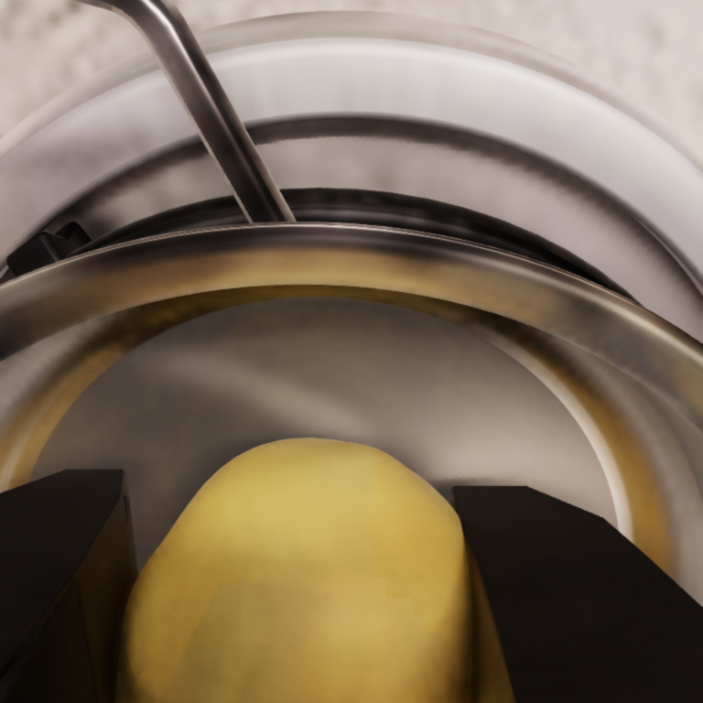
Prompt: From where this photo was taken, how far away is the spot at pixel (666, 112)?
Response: 96 millimetres.

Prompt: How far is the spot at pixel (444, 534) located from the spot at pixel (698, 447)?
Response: 26 millimetres.

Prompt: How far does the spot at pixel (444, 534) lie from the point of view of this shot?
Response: 65 millimetres.

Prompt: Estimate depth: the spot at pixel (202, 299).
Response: 83 millimetres.

